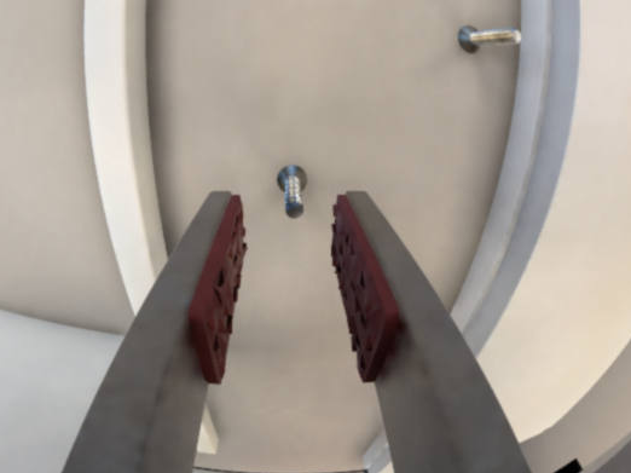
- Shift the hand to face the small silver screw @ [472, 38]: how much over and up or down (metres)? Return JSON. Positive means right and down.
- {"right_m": 0.061, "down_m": -0.055}
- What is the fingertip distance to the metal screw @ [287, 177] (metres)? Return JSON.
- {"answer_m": 0.028}
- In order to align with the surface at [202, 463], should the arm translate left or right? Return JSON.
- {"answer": "left"}
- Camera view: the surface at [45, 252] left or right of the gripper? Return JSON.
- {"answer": "left"}
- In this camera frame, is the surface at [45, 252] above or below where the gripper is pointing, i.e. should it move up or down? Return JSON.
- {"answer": "down"}
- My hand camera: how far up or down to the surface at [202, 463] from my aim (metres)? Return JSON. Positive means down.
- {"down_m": 0.303}
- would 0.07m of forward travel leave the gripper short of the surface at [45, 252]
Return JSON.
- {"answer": false}
